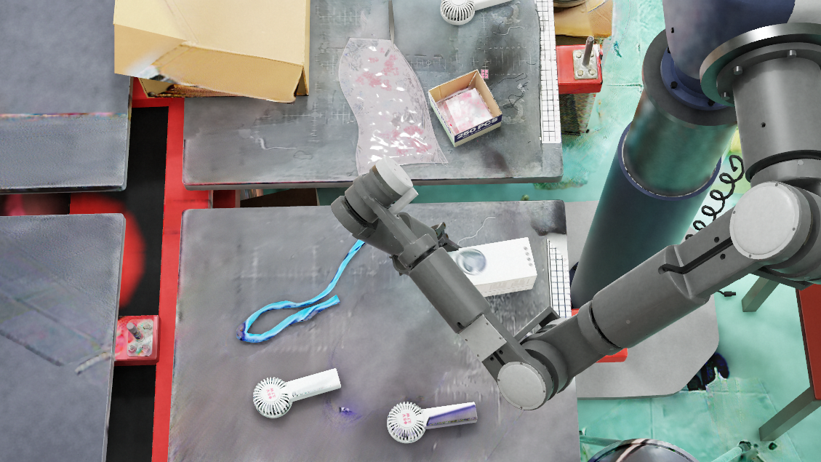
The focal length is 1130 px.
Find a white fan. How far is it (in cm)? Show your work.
Pixel: (298, 387)
Edge pixels: (253, 400), (339, 388)
Span in the image = sqrt((339 - 253)**2 + (400 - 388)**2) = 87 px
Physical span ~ 13.8 cm
Depth = focal length * physical span / span in the image = 1130 * 13.8 / 87 = 179.2 cm
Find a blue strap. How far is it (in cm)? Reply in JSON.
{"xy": [302, 313], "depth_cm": 184.6}
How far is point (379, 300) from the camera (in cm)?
185.4
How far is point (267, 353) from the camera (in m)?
1.834
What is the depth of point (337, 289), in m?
1.865
